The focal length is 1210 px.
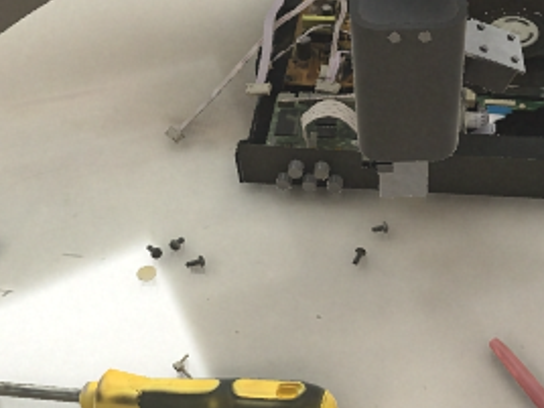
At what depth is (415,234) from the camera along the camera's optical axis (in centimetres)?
65.1

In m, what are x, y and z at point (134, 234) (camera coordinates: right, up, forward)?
(-0.072, -0.016, 0.668)

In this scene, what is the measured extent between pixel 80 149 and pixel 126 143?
26mm

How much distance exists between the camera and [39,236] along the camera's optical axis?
0.672 meters

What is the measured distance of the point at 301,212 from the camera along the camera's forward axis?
0.670 meters

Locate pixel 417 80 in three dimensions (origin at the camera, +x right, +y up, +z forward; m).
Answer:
(0.057, 0.049, 0.478)

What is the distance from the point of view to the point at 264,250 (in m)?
0.652

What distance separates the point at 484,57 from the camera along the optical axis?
0.544 metres

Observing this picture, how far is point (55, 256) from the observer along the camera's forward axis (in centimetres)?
66.1

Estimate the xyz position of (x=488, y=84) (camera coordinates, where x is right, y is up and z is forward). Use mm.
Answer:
(100, 56, 557)

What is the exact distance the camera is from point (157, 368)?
1.986ft

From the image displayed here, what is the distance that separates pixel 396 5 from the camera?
47.0cm

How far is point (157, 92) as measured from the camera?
74.7 cm
